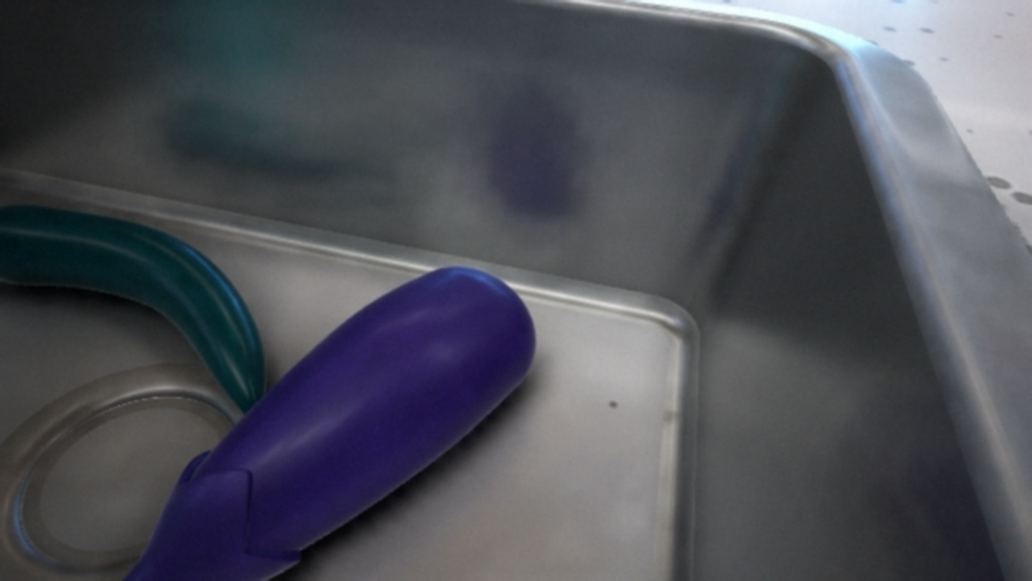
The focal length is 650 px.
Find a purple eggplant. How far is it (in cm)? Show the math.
Location: (336, 399)
Opposite edges: (276, 382), (373, 504)
Size in pixels = √((373 − 276)² + (504 − 382)²) = 156 px
True size ≈ 2.6 cm
Distance = focal length × true size ÷ size in pixels = 650 × 2.6 ÷ 156 = 10.8 cm
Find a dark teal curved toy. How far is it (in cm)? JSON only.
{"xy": [147, 260], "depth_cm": 14.4}
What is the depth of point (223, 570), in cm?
9.6
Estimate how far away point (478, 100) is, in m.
0.142
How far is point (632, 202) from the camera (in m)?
0.148
